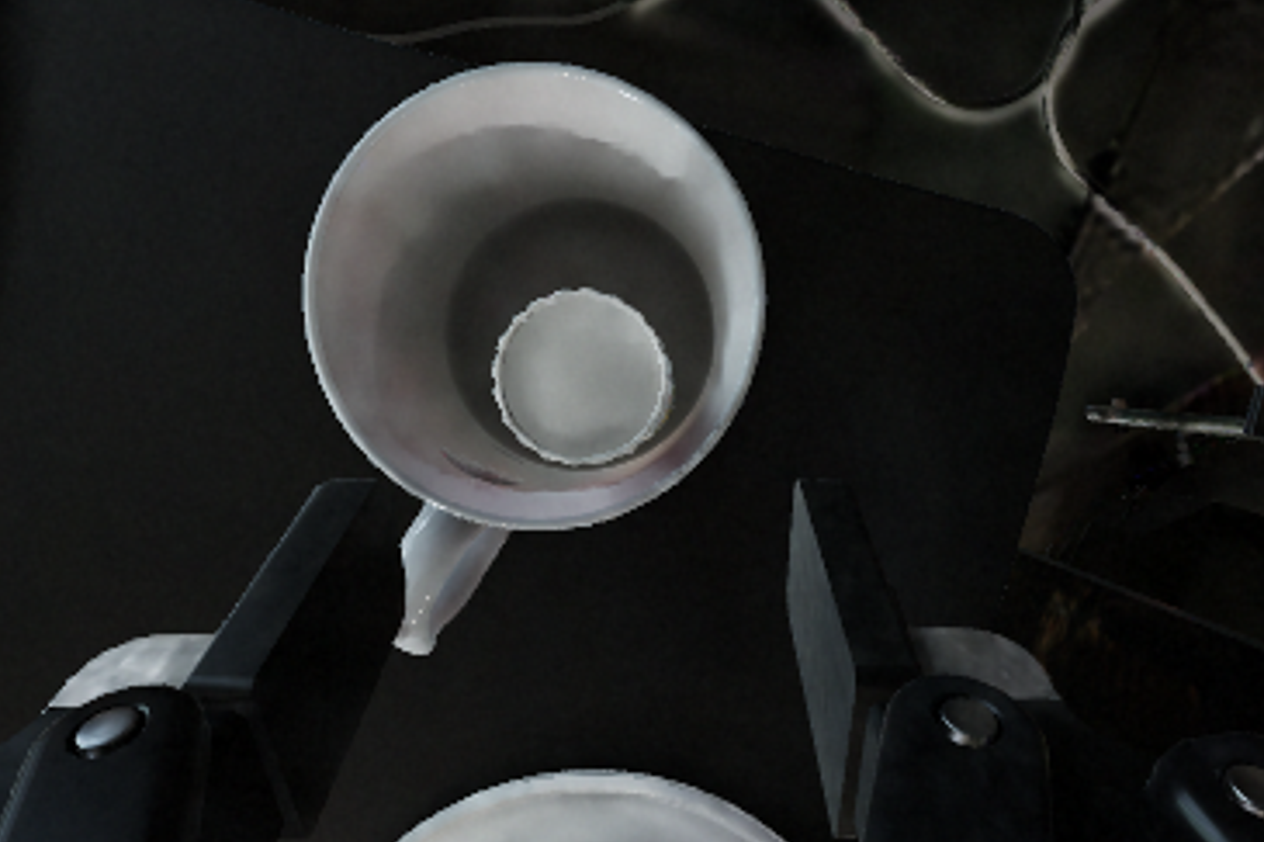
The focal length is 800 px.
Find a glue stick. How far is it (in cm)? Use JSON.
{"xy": [552, 389], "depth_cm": 13.6}
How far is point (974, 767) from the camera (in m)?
0.058
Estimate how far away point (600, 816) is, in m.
0.263
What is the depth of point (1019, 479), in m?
0.260
